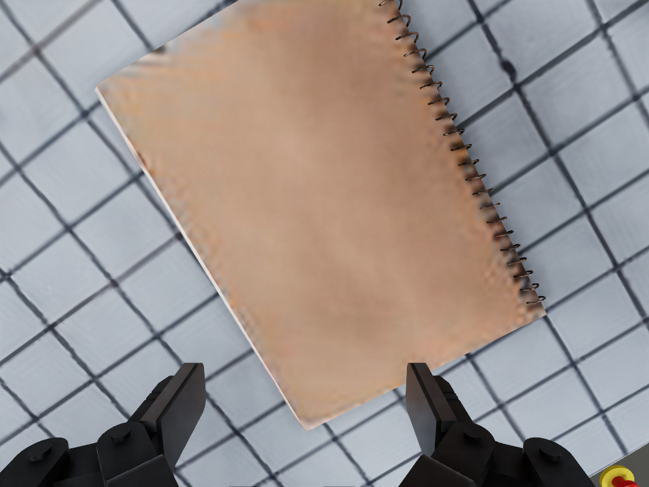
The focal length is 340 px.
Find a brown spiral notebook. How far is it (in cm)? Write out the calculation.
Pixel: (277, 217)
Endpoints: (194, 254), (455, 126)
Size in pixels = √((455 - 194)² + (254 - 126)²) = 291 px
Physical size ≈ 14.9 cm
Depth = focal length × physical size / size in pixels = 340 × 14.9 / 291 = 17.4 cm
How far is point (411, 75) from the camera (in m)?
0.164
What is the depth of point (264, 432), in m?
0.212
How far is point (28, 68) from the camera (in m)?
0.175
